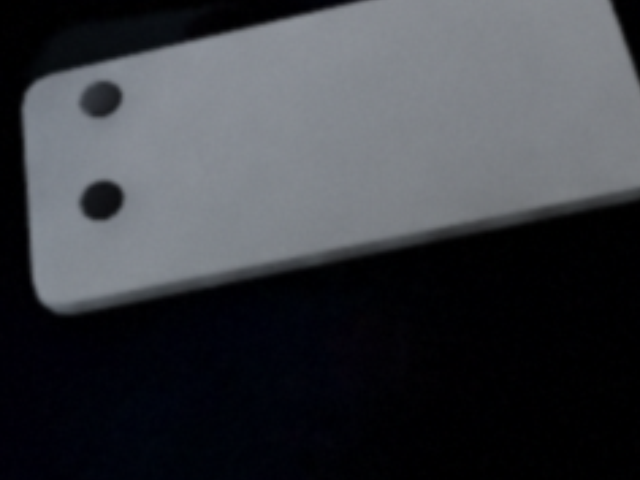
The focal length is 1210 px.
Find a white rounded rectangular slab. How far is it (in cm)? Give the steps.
Position in the image: (454, 96)
Edge pixels: (27, 194), (634, 69)
Apparent size = √((634 − 27)² + (194 − 69)²) = 620 px
True size ≈ 16.3 cm
Depth = focal length × true size / apparent size = 1210 × 16.3 / 620 = 31.8 cm
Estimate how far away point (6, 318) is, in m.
0.313
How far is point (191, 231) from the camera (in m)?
0.309
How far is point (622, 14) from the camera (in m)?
0.341
